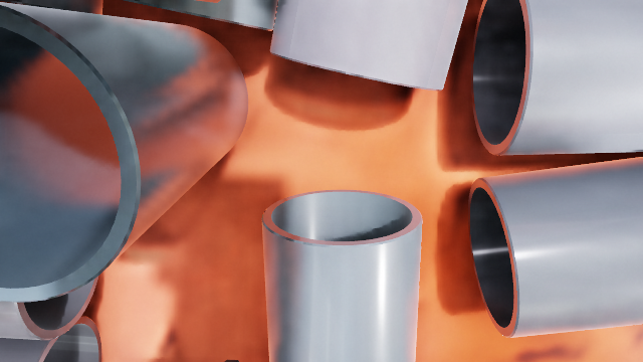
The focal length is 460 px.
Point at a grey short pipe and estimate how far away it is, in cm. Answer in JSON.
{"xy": [358, 277], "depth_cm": 7.6}
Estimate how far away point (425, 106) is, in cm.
9.8
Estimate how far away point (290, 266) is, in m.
0.08
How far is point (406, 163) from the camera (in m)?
0.10
